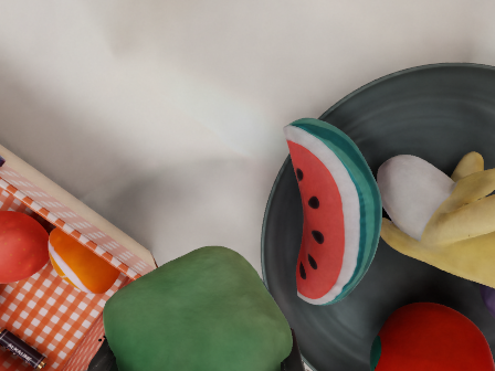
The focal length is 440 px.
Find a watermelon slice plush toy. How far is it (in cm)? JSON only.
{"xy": [349, 213], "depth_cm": 26.6}
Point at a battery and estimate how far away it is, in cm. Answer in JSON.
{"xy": [24, 348], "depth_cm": 34.3}
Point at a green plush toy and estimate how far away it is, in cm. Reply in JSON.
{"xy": [187, 335], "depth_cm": 13.6}
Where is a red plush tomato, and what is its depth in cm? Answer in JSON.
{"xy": [446, 347], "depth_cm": 27.3}
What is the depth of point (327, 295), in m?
0.301
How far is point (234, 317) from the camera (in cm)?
13.8
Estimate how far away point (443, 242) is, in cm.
27.3
